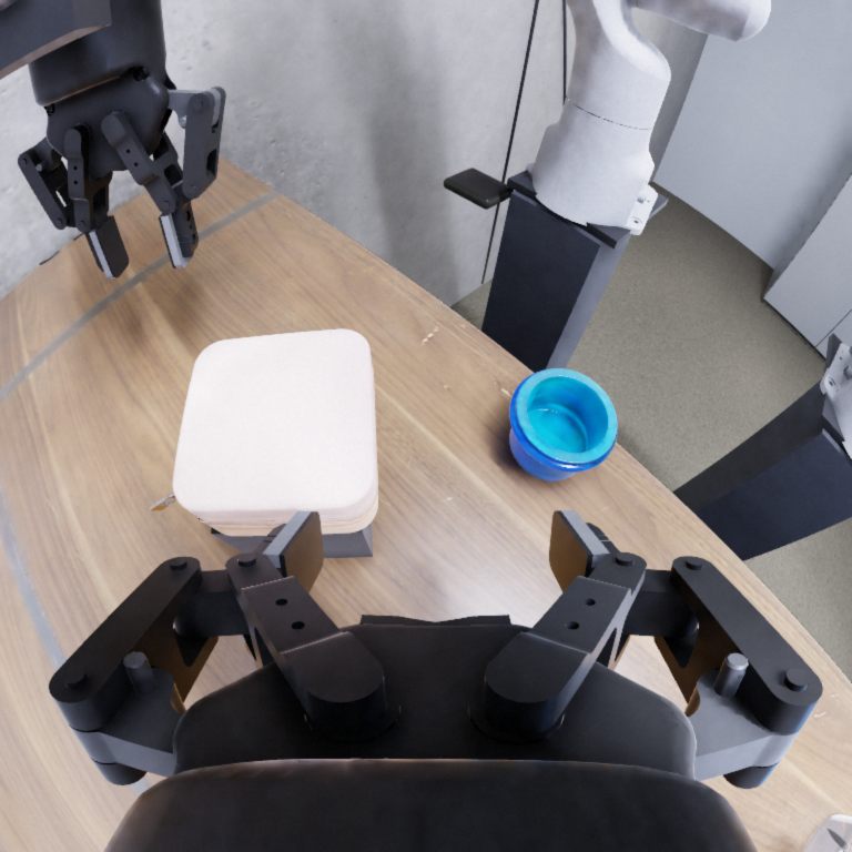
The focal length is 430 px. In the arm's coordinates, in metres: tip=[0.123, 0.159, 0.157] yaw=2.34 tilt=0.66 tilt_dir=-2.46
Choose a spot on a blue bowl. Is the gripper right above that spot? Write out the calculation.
Blue bowl: at (547, 446)
Spot straight below the gripper: (422, 581)
Error right in the image: about 0.080 m
Error up in the image: about 0.080 m
Image right, in the arm's axes = (cos(yaw), sin(yaw)) = (cos(2.34), sin(2.34)) = (-0.696, 0.718)
Image up, in the arm's axes = (-sin(yaw), cos(yaw)) = (-0.718, -0.696)
Move = error right * image right + error up * image up = 0.080 * (-0.696, 0.718) + 0.080 * (-0.718, -0.696) = (-0.113, 0.002) m
Goal = tip + move = (0.123, 0.159) + (-0.113, 0.002) = (0.010, 0.161) m
Length of the move = sqrt((-0.113)^2 + 0.002^2) = 0.113 m
Lined up (within 0.02 m)? 0.113 >= 0.02, so no
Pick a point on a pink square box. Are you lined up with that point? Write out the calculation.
Pink square box: at (301, 435)
Spot straight below the gripper: (422, 581)
Error right in the image: about -0.059 m
Error up in the image: about 0.048 m
Image right, in the arm's axes = (cos(yaw), sin(yaw)) = (cos(2.34), sin(2.34)) = (-0.696, 0.718)
Image up, in the arm's axes = (-sin(yaw), cos(yaw)) = (-0.718, -0.696)
Move = error right * image right + error up * image up = -0.059 * (-0.696, 0.718) + 0.048 * (-0.718, -0.696) = (0.007, -0.076) m
Goal = tip + move = (0.123, 0.159) + (0.007, -0.076) = (0.130, 0.083) m
Length of the move = sqrt(0.007^2 + (-0.076)^2) = 0.076 m
Lined up (within 0.02 m)? 0.076 >= 0.02, so no
